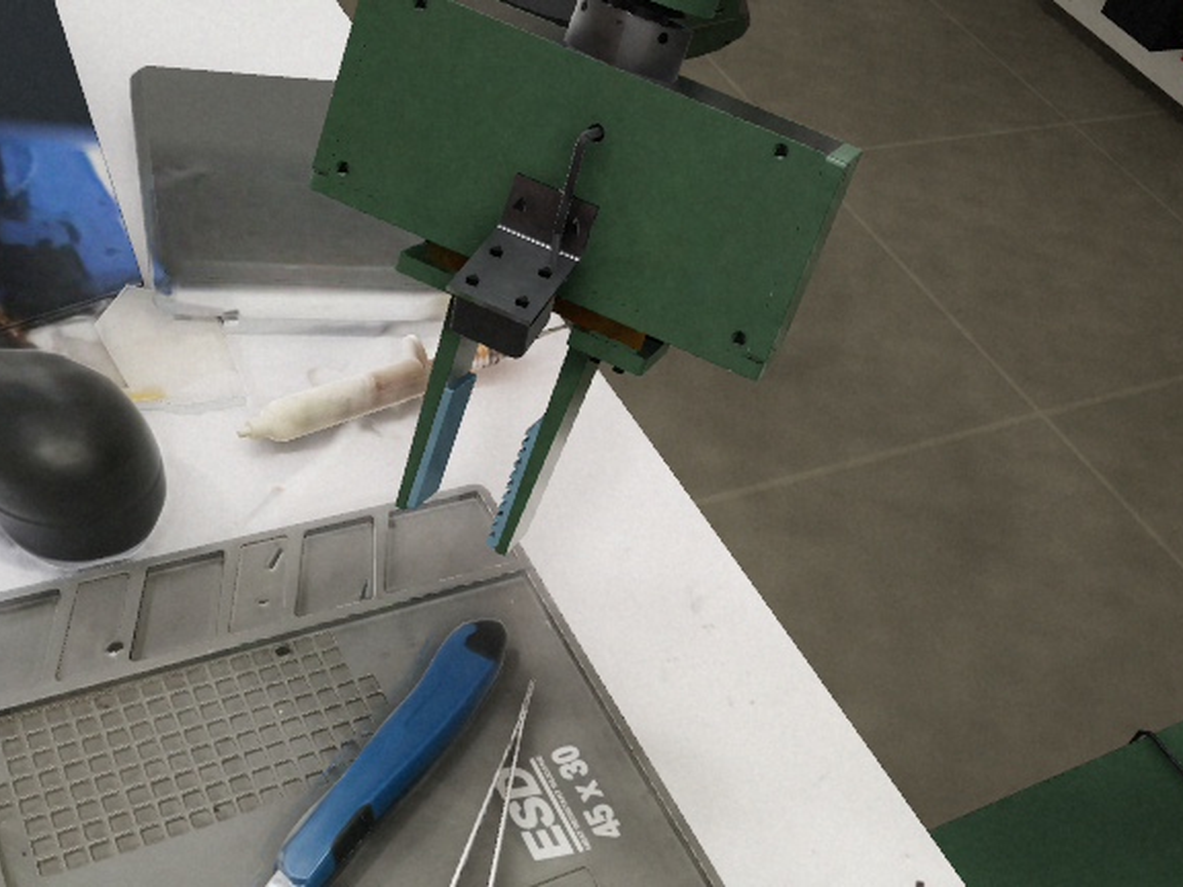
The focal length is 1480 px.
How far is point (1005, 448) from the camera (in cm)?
190.8
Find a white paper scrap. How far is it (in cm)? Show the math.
Position in the image: (167, 358)
Endpoints: (107, 351), (223, 338)
Size in the image = sqrt((223 - 107)^2 + (351 - 338)^2) = 117 px
Physical size: about 4.8 cm
Distance = focal length * physical size / size in the image = 1480 * 4.8 / 117 = 60.7 cm
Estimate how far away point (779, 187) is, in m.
0.425
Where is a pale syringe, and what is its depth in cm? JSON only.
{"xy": [311, 417], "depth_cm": 61.3}
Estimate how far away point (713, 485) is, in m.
1.732
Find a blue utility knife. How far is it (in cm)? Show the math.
Position in the image: (391, 770)
Endpoints: (367, 741), (418, 782)
Size in the image = sqrt((418 - 367)^2 + (782 - 741)^2) = 65 px
Physical size: about 2.3 cm
Distance = focal length * physical size / size in the image = 1480 * 2.3 / 65 = 52.4 cm
